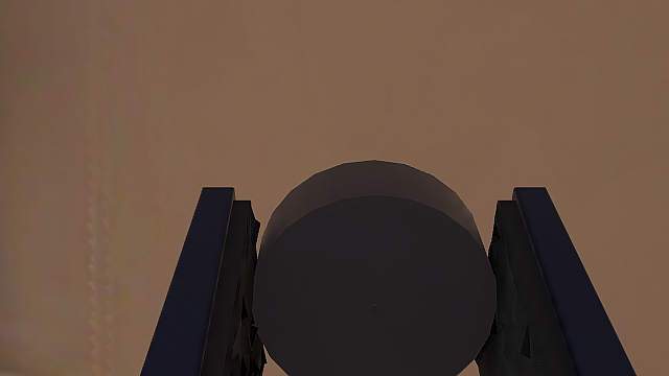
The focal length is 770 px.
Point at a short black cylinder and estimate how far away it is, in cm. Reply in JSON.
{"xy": [371, 255], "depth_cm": 8.4}
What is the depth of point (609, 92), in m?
0.17
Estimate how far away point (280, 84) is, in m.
0.18
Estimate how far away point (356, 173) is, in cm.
8.7
